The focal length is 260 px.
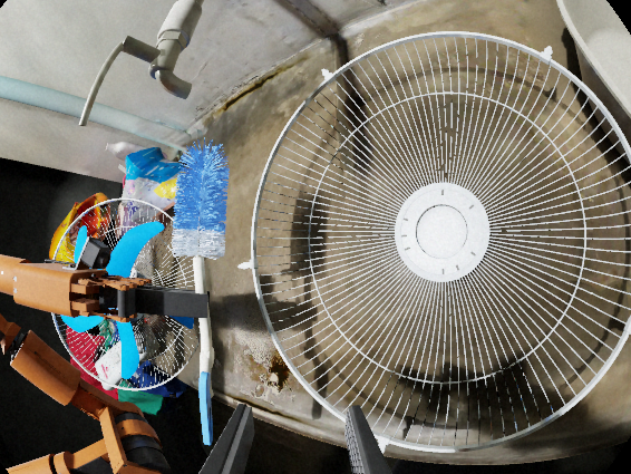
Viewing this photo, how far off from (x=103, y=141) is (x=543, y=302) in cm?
99.4

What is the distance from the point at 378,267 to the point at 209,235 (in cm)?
18.3

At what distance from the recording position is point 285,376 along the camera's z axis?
361 mm

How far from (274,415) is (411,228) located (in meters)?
0.347

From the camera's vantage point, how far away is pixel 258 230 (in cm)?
42.3

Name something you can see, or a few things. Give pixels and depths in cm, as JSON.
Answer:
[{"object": "water tap", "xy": [182, 19], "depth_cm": 13.7}]

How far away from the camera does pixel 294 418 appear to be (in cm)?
32.8

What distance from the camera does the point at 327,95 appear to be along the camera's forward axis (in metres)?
0.373

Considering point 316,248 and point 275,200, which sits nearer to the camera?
point 316,248

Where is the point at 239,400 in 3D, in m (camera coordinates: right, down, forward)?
(-0.135, 0.296, 0.396)

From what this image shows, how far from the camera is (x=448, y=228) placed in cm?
25.6

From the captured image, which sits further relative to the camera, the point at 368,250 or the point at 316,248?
the point at 316,248

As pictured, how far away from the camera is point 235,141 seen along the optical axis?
0.491m

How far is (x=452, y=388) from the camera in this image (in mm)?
233

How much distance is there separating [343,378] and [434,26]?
0.521 meters

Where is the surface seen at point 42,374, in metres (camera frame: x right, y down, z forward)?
(-0.319, 0.164, 0.156)

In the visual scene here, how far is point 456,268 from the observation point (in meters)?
0.242

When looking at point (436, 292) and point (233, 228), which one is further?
point (233, 228)
